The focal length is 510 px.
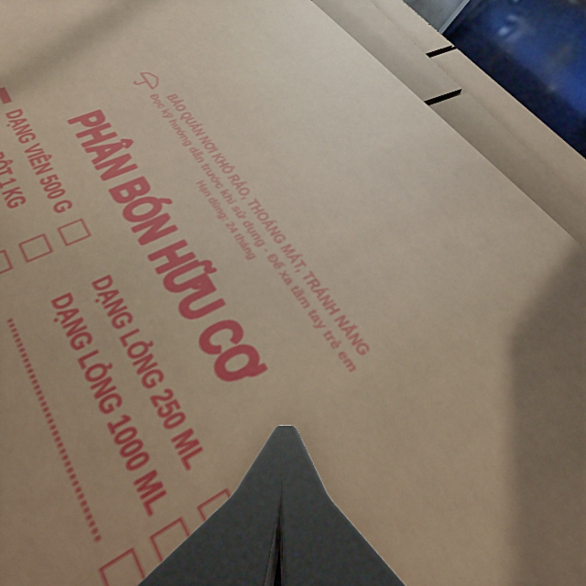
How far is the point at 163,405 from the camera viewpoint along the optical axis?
0.454ft

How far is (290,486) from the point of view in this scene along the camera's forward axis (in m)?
0.081

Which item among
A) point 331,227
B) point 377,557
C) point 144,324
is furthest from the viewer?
point 331,227

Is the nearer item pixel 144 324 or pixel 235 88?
pixel 144 324

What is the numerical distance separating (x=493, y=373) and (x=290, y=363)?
0.060m

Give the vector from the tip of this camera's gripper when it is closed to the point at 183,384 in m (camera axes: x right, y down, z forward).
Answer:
(-0.029, -0.010, 0.027)

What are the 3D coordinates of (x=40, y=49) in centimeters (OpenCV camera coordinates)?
(-10.7, -10.3, 21.5)

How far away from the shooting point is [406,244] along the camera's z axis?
17.1cm

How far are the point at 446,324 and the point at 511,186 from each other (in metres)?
0.068

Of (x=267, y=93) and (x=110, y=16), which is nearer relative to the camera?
(x=267, y=93)

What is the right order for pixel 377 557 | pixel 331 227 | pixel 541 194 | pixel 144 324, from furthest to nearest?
pixel 541 194 → pixel 331 227 → pixel 144 324 → pixel 377 557

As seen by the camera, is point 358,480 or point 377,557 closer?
point 377,557

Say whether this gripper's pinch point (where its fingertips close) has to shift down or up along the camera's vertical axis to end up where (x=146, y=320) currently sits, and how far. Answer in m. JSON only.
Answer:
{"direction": "up", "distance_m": 0.027}

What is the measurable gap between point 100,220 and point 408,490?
127 mm

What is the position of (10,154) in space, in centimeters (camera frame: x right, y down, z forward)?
(-10.2, -5.0, 18.3)

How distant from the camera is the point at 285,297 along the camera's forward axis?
0.158 m

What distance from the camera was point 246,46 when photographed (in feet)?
0.734

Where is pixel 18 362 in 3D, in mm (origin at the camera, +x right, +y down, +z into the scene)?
(-77, 19, 143)

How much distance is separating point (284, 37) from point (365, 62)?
3.9 centimetres

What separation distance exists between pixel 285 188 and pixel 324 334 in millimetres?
59

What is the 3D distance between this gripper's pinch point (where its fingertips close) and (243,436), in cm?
2.3

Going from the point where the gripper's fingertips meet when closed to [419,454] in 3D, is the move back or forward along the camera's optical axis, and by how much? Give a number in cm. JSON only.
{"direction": "forward", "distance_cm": 2.0}

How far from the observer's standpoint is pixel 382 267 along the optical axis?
16.6cm

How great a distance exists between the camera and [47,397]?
0.138m

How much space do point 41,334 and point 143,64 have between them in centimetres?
12.7

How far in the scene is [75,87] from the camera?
204mm

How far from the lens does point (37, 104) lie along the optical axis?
19.7 cm
